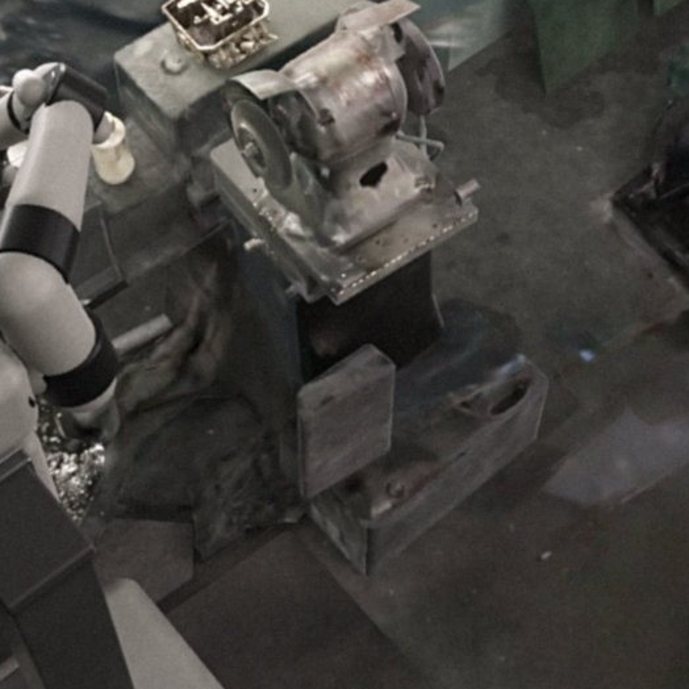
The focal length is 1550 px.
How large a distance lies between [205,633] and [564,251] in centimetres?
109.8

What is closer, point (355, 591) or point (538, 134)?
point (355, 591)

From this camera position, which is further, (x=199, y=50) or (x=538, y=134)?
(x=538, y=134)

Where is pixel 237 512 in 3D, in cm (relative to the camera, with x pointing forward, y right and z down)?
(289.0, -19.9, 31.0)

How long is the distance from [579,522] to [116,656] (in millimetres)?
1309

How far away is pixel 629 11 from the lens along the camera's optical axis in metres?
3.53

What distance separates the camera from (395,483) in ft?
9.00

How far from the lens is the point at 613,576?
2892mm

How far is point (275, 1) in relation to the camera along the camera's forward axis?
7.583 feet

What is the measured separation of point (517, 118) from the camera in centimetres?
344.4

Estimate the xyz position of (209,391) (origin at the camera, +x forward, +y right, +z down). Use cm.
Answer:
(308.2, -26.8, 9.2)

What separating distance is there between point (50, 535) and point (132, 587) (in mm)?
1103

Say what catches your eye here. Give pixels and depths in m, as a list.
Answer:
- grinding wheel machine (316, 100): 1.946 m
- grinder wheel (267, 146): 1.953 m

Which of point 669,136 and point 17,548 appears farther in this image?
point 669,136

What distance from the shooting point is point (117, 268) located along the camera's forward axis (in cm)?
238.2

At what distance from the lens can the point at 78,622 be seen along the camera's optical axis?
5.575 feet

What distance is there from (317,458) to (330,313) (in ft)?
0.81

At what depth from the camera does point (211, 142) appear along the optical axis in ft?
7.49
